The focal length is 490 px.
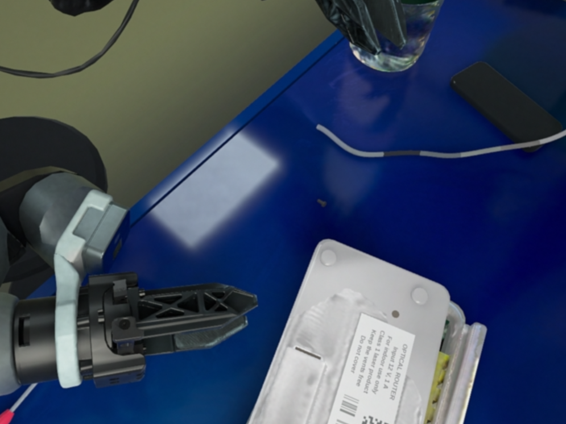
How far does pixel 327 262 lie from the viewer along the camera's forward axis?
0.353 m

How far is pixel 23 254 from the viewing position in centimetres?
52.2

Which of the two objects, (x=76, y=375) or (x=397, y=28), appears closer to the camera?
(x=76, y=375)

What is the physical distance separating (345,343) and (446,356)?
0.082 meters

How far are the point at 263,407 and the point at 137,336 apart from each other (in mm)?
95

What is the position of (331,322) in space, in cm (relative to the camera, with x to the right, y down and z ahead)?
(3.3, 7.6, 33.6)

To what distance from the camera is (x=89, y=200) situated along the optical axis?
318 mm

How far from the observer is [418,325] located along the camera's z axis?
1.132 feet

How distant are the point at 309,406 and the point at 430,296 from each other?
0.119 meters

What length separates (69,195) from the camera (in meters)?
0.509

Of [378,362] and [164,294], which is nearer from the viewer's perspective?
[164,294]

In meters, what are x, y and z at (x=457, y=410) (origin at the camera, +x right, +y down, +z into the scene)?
(0.115, 0.130, 0.323)

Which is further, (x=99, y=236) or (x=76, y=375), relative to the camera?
(x=99, y=236)

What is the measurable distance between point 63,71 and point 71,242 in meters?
0.204

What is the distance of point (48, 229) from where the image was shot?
1.643 feet

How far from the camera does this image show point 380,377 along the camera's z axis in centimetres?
32.4

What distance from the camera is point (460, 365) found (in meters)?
0.344
